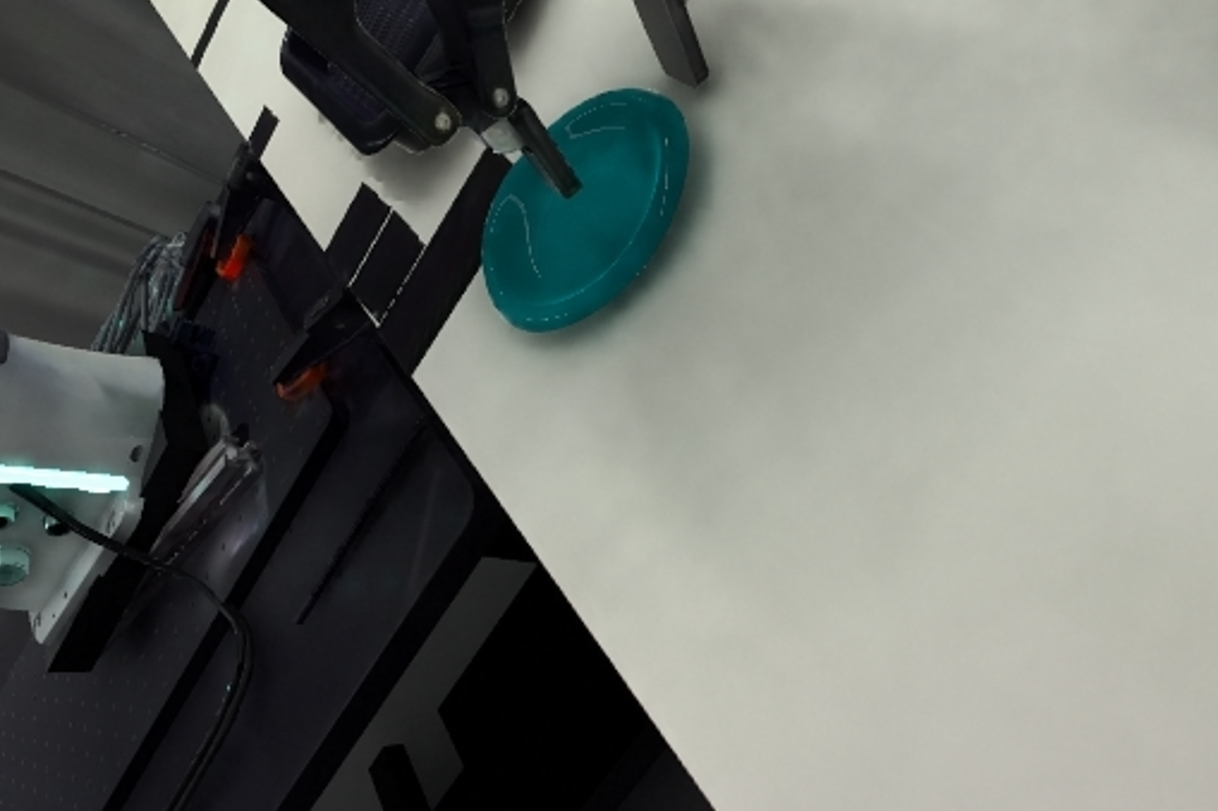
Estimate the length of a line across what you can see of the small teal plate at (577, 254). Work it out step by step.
Real size: about 9.9 cm
Edges: (493, 301), (681, 112)
Apparent size = sqrt((681 - 493)^2 + (301 - 112)^2) = 267 px
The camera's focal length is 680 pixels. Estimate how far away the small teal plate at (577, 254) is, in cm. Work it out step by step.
Distance from the camera = focal length * real size / apparent size = 680 * 9.9 / 267 = 25.2 cm
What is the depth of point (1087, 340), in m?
0.151
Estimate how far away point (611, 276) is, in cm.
23.2
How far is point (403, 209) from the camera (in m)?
0.363
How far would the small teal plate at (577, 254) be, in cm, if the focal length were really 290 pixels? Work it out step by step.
Distance from the camera = focal length * real size / apparent size = 290 * 9.9 / 267 = 10.8 cm
